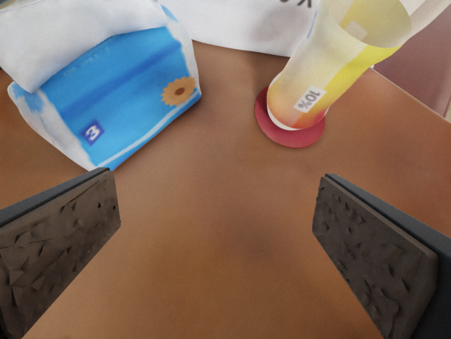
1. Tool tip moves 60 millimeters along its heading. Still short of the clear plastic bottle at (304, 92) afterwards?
Yes.
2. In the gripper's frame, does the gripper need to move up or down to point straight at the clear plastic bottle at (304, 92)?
It's up in the gripper's frame.
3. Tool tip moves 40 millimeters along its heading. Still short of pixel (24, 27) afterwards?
Yes.
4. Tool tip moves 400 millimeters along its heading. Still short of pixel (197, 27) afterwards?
No.
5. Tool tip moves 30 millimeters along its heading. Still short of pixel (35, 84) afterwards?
Yes.
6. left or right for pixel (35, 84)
From what I can see, left.
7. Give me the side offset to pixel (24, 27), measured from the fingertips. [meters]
Roughly 0.105 meters to the left.
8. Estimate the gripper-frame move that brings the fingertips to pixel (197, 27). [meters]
Move 0.032 meters to the left, 0.130 meters up and 0.220 meters forward.
